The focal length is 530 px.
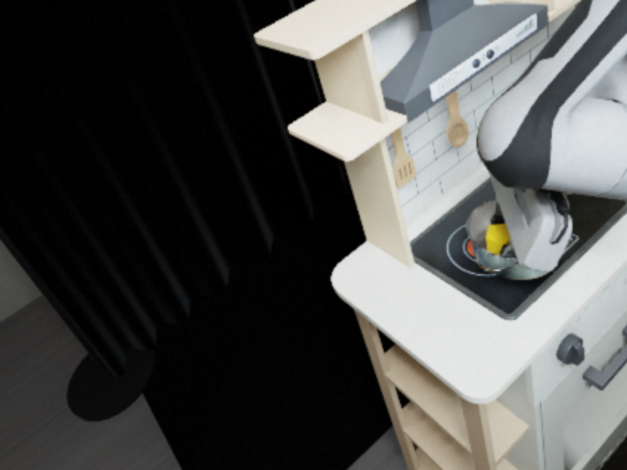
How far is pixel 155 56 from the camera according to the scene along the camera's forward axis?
48.57 inches

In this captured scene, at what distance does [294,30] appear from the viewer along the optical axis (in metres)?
0.56

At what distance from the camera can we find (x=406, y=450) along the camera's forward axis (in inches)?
43.43

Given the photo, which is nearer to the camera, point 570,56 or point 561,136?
point 570,56

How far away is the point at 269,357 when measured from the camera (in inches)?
57.49

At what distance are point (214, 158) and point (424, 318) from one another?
0.88 m

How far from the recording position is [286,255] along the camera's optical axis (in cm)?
171.3

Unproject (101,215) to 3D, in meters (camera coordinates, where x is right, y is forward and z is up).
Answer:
(-0.553, 1.335, 0.060)

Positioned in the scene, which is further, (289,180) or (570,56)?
(289,180)

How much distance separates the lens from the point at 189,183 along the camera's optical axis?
149.0cm

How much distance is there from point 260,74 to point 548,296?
3.209 feet

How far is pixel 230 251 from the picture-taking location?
5.579 feet

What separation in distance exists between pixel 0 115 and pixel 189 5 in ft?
1.73

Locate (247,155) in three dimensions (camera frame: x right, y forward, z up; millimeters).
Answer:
(-208, 1582, 256)

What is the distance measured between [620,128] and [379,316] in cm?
38.9

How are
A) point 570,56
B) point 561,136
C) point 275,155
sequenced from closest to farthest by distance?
point 570,56 < point 561,136 < point 275,155

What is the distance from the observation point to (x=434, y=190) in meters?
0.90
